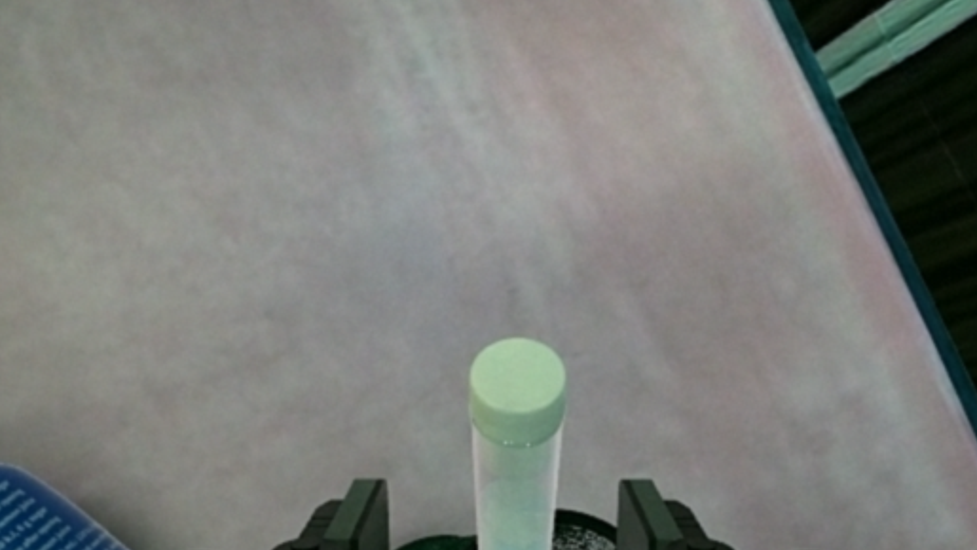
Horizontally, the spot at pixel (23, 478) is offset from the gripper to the left.
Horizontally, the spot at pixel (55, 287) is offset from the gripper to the left.
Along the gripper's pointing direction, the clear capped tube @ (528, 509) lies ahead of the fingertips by 12 millimetres.
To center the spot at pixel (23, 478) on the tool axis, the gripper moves 140 millimetres left and 10 millimetres down.
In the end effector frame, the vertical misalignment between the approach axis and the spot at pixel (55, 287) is 38 millimetres up.
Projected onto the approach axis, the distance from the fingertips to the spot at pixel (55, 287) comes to 131 millimetres.
